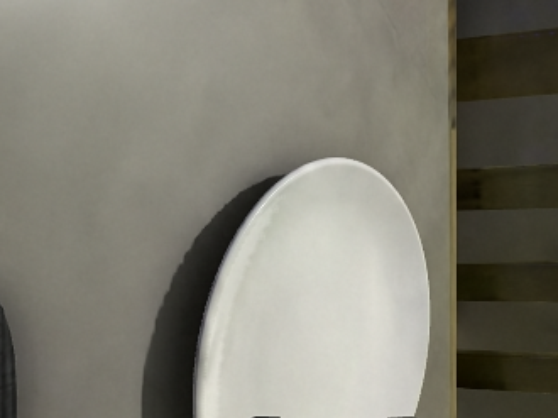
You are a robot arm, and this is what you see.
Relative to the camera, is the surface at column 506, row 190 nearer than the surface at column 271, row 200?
Nope.
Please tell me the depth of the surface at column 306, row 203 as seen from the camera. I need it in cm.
24.5 cm.
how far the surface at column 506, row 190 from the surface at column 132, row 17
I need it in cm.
28.7 cm.
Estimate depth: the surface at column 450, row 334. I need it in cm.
35.8 cm.
